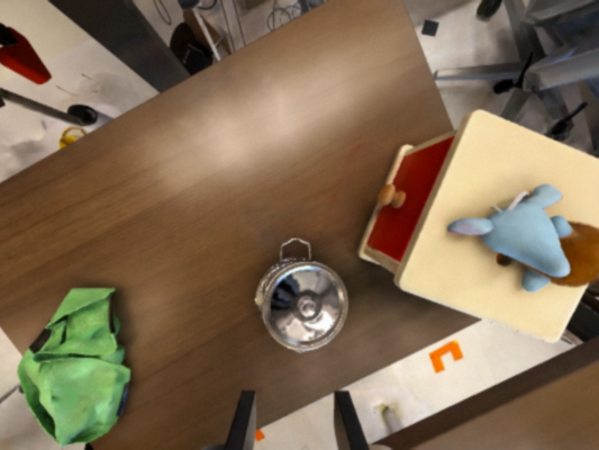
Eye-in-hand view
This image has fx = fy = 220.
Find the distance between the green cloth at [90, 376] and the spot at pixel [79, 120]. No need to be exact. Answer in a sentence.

I'd say 40cm.

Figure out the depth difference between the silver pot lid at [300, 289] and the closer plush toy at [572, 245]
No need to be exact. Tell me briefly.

Something like 9cm.

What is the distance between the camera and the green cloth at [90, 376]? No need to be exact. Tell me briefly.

Somewhere near 26cm.

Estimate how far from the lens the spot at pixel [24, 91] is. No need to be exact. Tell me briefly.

Approximately 84cm.

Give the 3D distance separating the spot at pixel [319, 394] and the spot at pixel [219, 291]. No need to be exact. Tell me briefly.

Estimated: 20cm.

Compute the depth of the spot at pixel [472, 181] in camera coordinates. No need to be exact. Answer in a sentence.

The camera is 18cm from the spot at pixel [472, 181].

